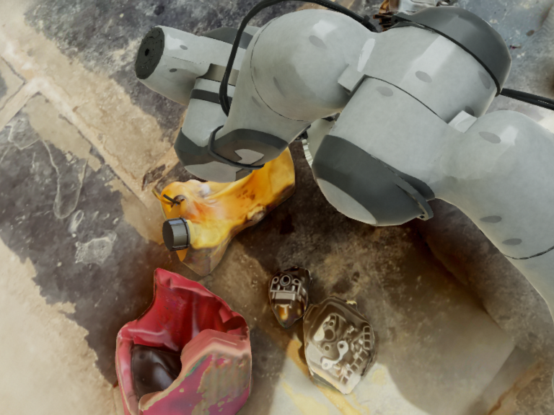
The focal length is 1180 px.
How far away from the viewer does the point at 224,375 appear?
65.00 inches

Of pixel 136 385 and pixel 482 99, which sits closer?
pixel 482 99

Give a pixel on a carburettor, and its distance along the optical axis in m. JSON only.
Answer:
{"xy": [288, 308], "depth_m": 1.703}

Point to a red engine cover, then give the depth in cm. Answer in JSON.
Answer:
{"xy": [175, 349], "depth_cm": 176.2}

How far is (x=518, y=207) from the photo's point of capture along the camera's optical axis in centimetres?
100.8

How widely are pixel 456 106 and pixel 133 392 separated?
83.7 cm

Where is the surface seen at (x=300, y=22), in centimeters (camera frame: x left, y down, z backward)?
(-2.2, -17.2, -110.3)

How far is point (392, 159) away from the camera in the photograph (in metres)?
1.034

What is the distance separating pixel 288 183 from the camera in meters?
1.772

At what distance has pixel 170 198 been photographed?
1734mm

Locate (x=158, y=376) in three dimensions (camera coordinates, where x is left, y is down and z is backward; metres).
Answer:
(0.173, 0.247, -1.724)

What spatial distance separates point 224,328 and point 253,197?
0.720ft

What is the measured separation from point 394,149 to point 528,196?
12.1cm

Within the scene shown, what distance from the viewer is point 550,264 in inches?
41.01

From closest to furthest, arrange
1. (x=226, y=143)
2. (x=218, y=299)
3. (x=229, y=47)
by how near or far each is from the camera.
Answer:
(x=226, y=143) → (x=229, y=47) → (x=218, y=299)

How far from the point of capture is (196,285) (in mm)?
1702

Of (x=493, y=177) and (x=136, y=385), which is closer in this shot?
(x=493, y=177)

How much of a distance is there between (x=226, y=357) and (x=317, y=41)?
2.183ft

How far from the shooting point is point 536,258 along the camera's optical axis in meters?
1.041
